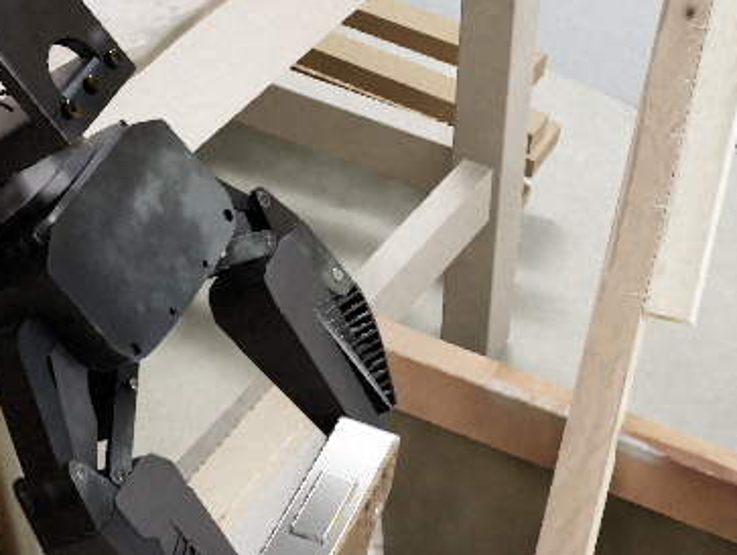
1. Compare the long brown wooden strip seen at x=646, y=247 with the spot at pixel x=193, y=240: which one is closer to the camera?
The spot at pixel x=193, y=240 is closer to the camera.
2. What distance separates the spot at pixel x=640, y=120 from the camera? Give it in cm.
Looks like 96.3 centimeters.
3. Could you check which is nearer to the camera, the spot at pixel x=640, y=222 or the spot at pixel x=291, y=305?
The spot at pixel x=291, y=305, it seems.
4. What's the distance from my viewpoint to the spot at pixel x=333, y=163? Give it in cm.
About 165.9 centimeters.
